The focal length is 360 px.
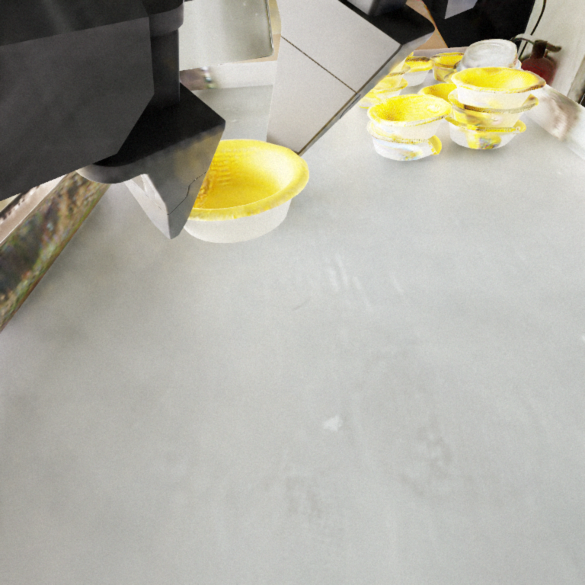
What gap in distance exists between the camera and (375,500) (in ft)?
0.40

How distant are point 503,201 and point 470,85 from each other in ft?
0.32

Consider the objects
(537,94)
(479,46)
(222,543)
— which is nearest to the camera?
(222,543)

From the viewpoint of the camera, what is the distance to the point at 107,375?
0.531 ft

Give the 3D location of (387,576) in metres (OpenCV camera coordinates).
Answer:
(0.028, 0.083, 0.106)

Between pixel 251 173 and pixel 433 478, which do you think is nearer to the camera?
pixel 433 478

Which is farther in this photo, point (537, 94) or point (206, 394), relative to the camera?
point (537, 94)

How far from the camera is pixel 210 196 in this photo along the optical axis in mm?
165

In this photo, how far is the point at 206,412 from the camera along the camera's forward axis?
0.15 metres

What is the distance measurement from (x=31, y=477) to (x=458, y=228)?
0.24m

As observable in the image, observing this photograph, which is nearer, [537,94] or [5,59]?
[5,59]

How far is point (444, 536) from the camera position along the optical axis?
0.11 meters

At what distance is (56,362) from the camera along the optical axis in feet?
0.55

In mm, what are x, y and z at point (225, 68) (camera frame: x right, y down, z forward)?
(-86, -286, 461)

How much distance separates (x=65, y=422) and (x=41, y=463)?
16 millimetres

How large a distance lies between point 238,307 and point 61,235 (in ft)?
0.47

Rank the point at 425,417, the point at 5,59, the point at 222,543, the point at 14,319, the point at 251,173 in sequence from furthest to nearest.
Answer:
the point at 14,319 → the point at 251,173 → the point at 425,417 → the point at 222,543 → the point at 5,59

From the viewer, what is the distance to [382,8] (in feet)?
0.39

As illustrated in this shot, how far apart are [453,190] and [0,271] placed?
285 mm

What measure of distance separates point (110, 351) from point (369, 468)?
0.415 feet

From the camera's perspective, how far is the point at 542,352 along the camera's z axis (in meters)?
0.16

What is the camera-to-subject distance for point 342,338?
0.554 ft

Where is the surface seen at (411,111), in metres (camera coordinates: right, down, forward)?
(0.101, -0.153, 0.306)
